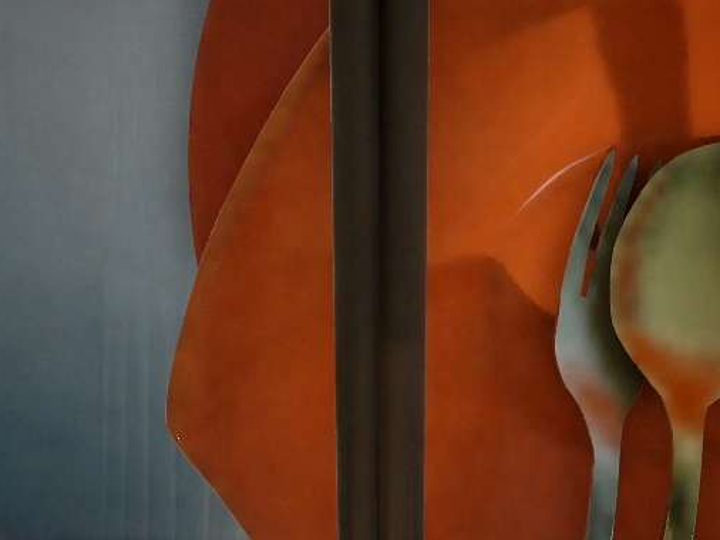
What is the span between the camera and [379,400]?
0.058 metres

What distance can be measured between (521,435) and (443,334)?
39mm

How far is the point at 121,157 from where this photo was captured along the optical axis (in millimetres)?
179

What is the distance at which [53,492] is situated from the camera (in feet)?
0.766

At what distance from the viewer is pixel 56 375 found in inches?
8.37

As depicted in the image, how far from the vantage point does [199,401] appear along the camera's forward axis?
100 mm

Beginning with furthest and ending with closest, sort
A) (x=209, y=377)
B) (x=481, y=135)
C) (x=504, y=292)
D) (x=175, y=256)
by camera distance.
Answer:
(x=175, y=256) → (x=504, y=292) → (x=481, y=135) → (x=209, y=377)

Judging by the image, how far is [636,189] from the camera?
139 mm

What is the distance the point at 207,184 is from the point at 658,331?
0.110m

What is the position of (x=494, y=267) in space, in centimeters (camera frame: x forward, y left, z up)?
(15.1, -3.4, 0.1)

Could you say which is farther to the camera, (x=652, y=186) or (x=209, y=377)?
(x=652, y=186)

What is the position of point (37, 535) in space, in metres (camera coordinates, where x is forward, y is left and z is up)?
(0.243, 0.130, -0.107)

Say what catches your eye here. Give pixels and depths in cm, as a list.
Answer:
- silver fork (578,330): 13.9 cm
- brown chopsticks (376,50): 4.9 cm

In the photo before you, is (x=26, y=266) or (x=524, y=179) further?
(x=26, y=266)

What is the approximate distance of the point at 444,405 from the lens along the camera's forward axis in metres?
0.154

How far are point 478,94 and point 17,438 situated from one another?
0.696 feet

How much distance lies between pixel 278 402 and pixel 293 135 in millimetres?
54

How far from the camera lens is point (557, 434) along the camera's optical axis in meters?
0.165
